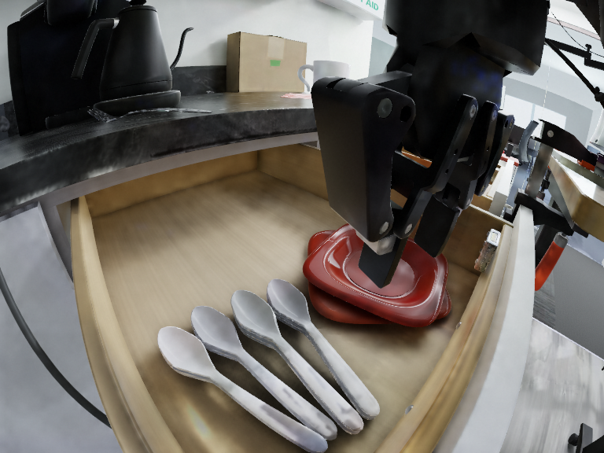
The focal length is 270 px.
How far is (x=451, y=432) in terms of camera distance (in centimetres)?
6.9

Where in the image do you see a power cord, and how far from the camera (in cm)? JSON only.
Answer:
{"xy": [85, 404], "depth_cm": 11.9}

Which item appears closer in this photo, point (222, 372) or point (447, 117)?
point (447, 117)

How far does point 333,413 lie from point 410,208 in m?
0.14

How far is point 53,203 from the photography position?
0.644ft

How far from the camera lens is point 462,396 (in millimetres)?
91

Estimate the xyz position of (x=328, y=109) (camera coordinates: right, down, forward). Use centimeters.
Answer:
(0.8, -3.6, 7.7)

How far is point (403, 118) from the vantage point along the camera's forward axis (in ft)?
0.24

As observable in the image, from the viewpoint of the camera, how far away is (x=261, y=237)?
34.2cm

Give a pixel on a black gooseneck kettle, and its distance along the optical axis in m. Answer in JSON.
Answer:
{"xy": [141, 40], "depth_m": 0.311}

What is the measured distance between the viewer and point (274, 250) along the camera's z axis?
0.32 m

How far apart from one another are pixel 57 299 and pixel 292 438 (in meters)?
0.30

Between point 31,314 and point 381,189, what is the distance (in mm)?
381

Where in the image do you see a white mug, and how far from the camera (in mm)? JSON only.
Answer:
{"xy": [329, 66], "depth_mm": 411}

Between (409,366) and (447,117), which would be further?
(409,366)

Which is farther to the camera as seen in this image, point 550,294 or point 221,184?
point 550,294

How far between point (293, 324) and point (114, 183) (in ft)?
0.81

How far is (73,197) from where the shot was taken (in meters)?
0.21

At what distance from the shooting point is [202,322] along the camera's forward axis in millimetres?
203

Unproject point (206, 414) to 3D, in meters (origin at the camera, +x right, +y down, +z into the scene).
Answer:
(-0.067, 0.132, 0.145)
